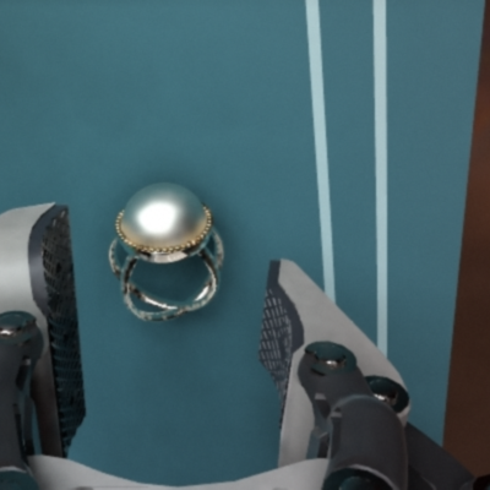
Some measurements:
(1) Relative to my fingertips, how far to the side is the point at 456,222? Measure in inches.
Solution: 3.2 inches right
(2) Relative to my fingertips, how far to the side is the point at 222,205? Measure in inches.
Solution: 0.6 inches right
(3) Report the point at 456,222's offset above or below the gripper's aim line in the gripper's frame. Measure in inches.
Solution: 0.1 inches up
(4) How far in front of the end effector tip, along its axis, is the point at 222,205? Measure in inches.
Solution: 0.9 inches
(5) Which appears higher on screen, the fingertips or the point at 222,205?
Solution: the point at 222,205
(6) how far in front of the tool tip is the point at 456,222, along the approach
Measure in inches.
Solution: 1.0 inches
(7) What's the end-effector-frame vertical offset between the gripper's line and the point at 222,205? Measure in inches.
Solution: 0.3 inches up
